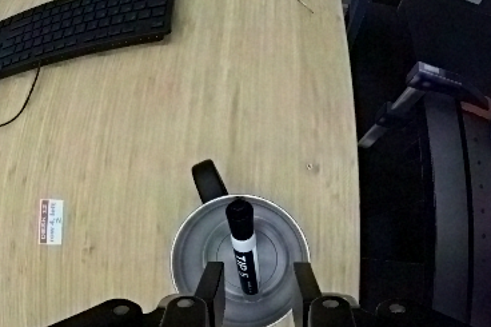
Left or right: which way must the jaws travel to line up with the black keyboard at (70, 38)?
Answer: Left
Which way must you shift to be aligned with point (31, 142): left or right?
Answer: Left
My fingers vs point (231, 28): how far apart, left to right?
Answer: 36 mm to the left
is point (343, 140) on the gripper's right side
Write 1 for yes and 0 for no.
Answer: 1
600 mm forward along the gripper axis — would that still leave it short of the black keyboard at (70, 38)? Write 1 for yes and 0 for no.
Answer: 0
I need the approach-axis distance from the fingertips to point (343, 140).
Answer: 206 mm
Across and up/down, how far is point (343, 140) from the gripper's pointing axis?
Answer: 89 mm to the right / 67 mm up
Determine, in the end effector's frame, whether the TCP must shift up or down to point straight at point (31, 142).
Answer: Up
